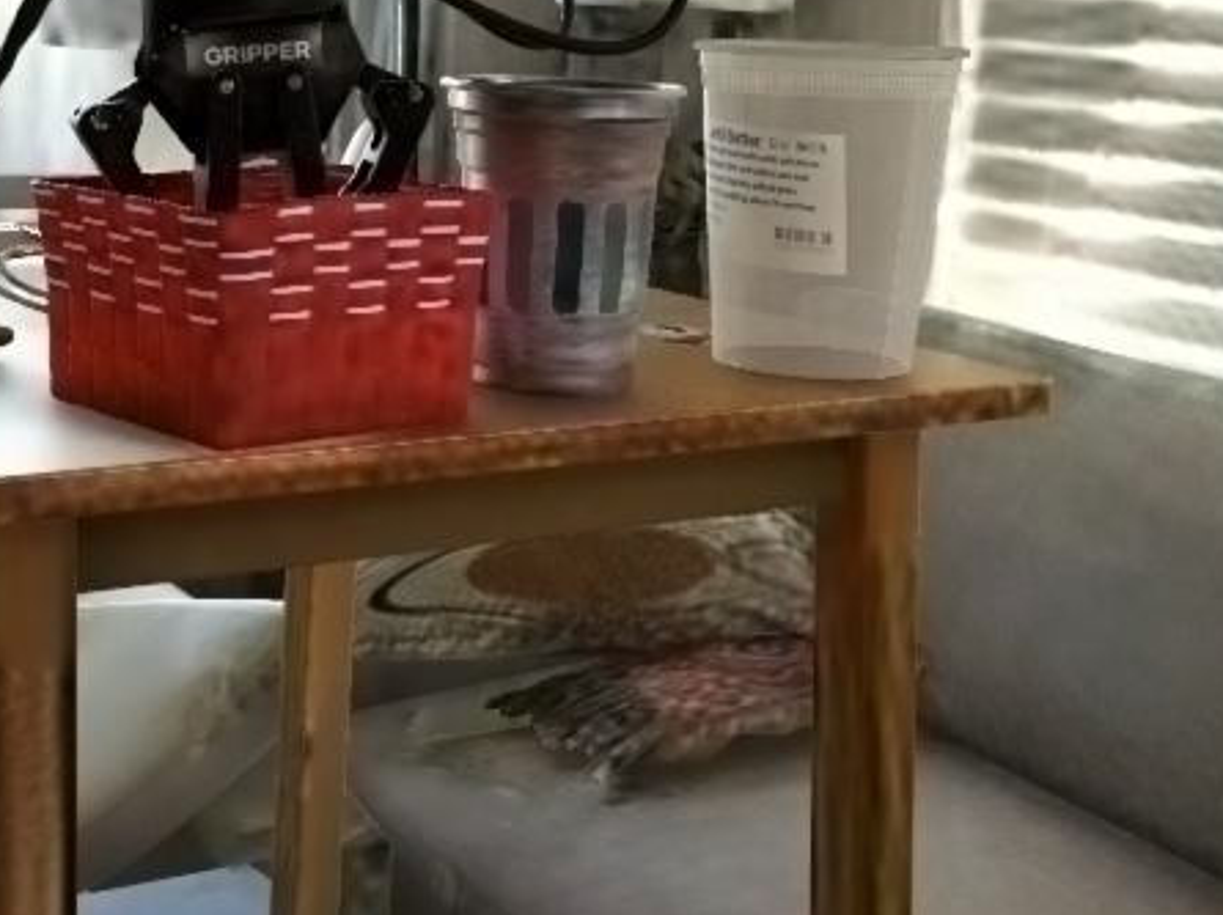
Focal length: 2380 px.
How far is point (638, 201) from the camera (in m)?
0.939
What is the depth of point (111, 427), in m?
0.855
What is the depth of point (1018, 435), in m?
2.188
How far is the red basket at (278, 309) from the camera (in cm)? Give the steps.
Physical size ≈ 16.2 cm
Edges: (47, 320), (477, 292)
Apparent size = √((477 − 47)² + (320 − 292)²) = 431 px
Distance from the camera = focal length × physical size / apparent size = 2380 × 16.2 / 431 = 89.5 cm
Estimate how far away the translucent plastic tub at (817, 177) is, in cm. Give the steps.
Physical size ≈ 14.3 cm
Edges: (822, 381), (831, 41)
Apparent size = √((831 − 822)² + (381 − 41)²) = 340 px
Distance from the camera = focal length × physical size / apparent size = 2380 × 14.3 / 340 = 100.1 cm
